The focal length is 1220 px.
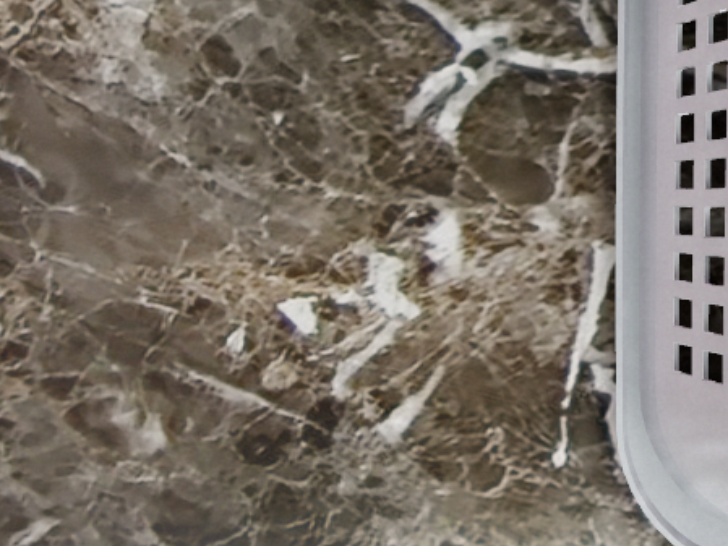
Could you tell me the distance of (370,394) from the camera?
29.9 centimetres

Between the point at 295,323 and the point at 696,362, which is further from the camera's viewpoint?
the point at 295,323

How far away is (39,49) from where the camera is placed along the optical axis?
300 millimetres

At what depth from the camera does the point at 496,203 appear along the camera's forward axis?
296mm

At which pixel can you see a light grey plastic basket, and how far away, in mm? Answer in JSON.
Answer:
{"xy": [678, 438], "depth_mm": 280}

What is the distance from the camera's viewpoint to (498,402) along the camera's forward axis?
0.298 m

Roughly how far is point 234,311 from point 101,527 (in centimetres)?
6.3

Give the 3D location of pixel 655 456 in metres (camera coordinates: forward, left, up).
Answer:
(0.293, -0.071, -0.044)

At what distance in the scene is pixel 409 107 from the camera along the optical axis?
0.296 m

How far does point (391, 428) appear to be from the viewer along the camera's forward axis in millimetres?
299

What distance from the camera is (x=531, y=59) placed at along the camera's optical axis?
294 mm

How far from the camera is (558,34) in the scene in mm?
293

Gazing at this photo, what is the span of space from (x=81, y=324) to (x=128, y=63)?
65mm

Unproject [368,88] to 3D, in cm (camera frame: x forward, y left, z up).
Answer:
(29.6, -0.1, 4.5)

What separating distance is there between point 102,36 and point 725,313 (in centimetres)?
16.0

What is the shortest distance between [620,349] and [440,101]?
0.242 feet

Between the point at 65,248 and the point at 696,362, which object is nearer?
the point at 696,362

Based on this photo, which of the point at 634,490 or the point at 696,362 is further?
the point at 634,490
